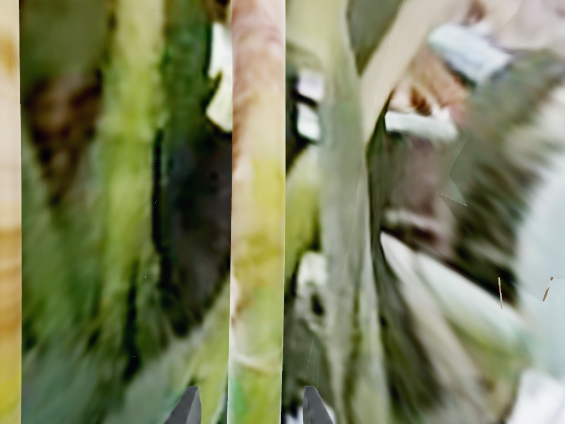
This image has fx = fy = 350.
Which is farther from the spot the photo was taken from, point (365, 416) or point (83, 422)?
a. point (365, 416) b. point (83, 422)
a

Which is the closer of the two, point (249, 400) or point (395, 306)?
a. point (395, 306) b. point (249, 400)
b

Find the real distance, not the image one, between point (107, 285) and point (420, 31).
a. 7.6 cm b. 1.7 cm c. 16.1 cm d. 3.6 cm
c

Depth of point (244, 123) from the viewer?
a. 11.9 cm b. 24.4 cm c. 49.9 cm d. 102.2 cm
a

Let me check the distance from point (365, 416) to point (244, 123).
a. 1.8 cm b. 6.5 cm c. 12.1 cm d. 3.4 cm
c

